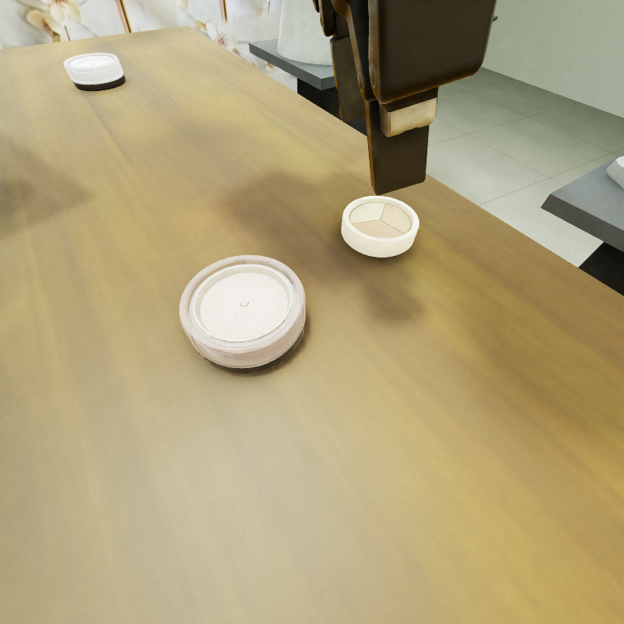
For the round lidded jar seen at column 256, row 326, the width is 5.7 cm.
